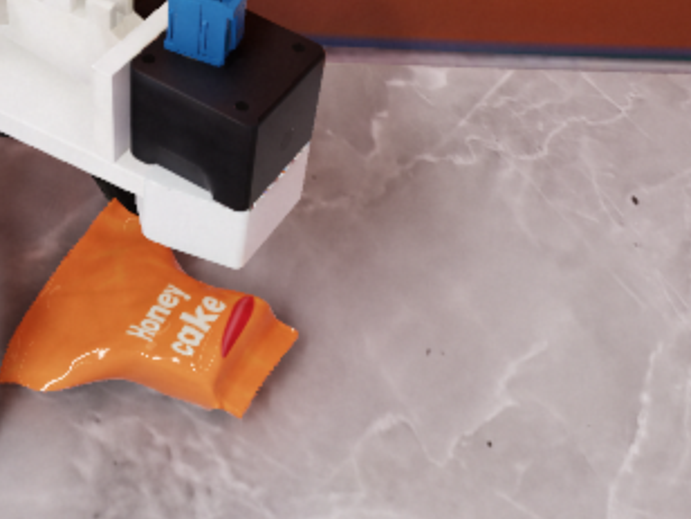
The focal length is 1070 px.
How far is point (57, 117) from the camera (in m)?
0.232
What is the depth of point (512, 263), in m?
0.385
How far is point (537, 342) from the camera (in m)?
0.368
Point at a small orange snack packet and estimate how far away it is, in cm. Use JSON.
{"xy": [115, 299], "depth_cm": 32.5}
